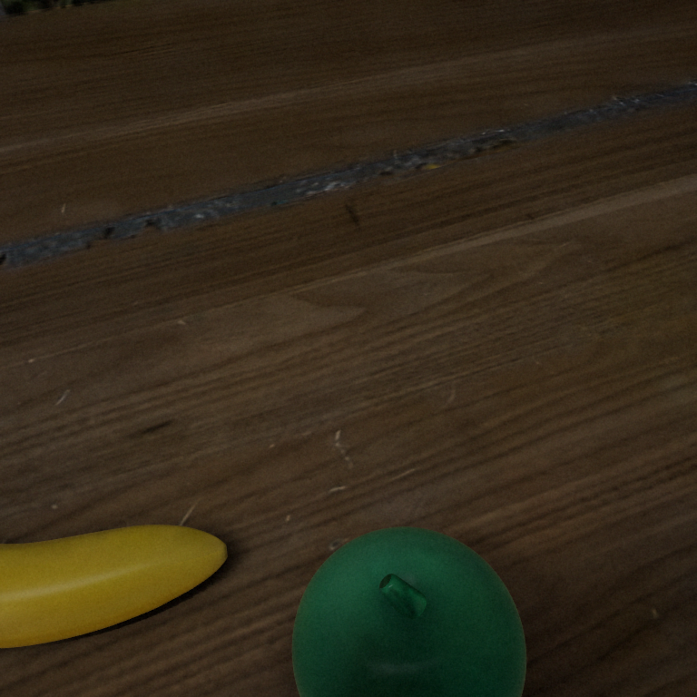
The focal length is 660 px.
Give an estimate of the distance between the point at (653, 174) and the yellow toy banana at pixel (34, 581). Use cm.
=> About 39.5 centimetres, straight-line.
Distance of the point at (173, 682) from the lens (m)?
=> Around 0.240 metres.
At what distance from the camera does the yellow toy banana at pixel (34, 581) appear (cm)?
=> That's 22.8 centimetres.
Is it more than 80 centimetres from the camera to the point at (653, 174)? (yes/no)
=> no
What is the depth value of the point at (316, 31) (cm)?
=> I'd say 50.6 centimetres.
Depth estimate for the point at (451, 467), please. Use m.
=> About 0.291 metres.
